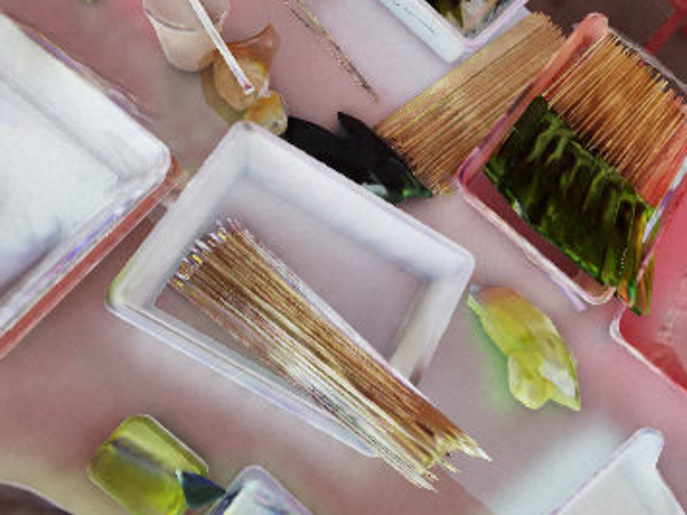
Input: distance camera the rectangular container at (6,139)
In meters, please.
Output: Roughly 0.736 m from the viewpoint.
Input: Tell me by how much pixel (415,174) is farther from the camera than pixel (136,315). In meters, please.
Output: 0.181 m farther.
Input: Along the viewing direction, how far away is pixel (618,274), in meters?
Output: 0.802 m, roughly.
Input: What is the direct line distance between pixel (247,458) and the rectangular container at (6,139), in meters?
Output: Straight line: 0.423 m.
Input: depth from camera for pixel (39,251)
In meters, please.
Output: Approximately 0.721 m.
